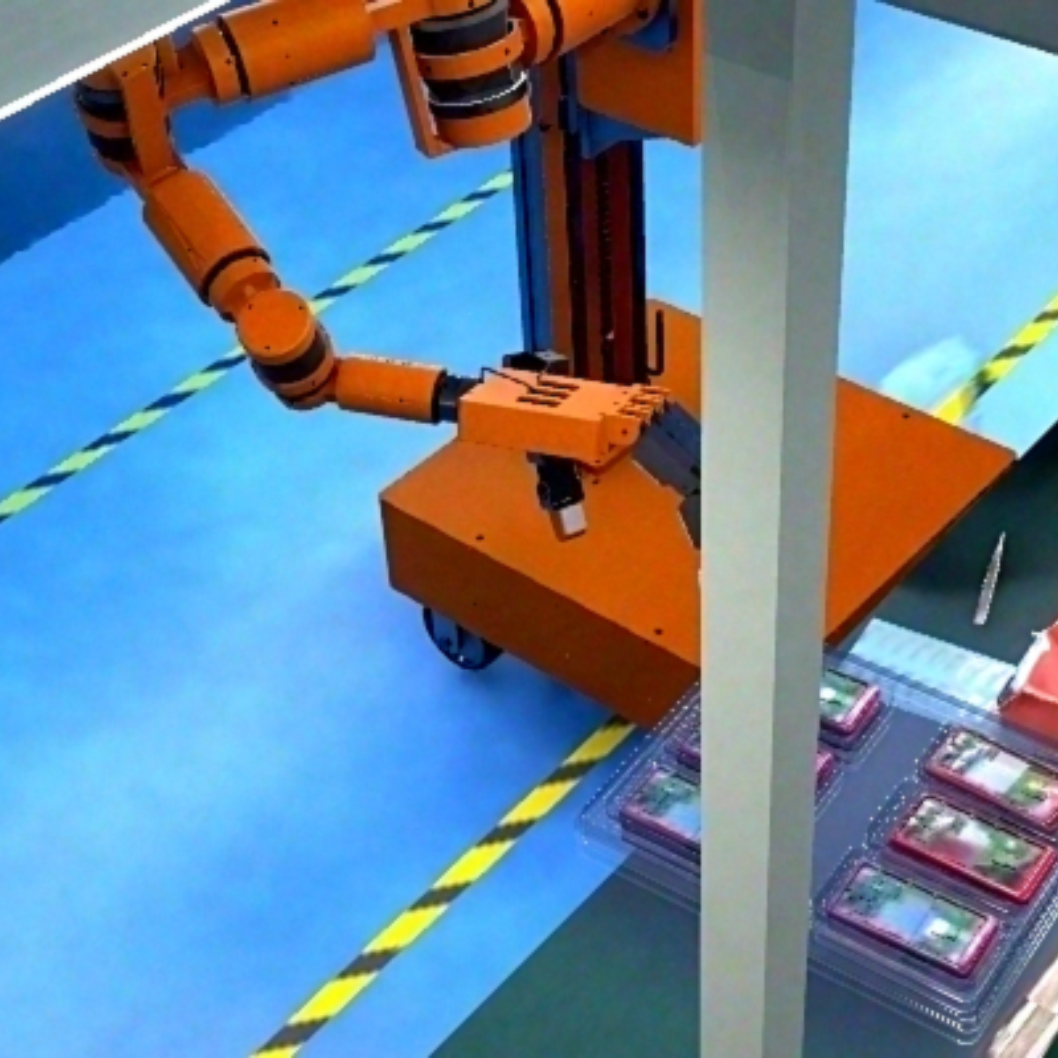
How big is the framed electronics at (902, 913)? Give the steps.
Real size ≈ 12.4 cm
Edge pixels: (841, 886), (986, 952)
Apparent size = √((986 − 841)² + (952 − 886)²) = 159 px
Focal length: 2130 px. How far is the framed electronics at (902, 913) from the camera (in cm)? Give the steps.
Depth = focal length × real size / apparent size = 2130 × 12.4 / 159 = 166.1 cm
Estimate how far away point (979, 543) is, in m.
2.062
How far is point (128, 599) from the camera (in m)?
3.106
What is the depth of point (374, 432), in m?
3.395
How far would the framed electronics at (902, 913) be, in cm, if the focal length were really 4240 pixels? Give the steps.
Depth = focal length × real size / apparent size = 4240 × 12.4 / 159 = 330.7 cm
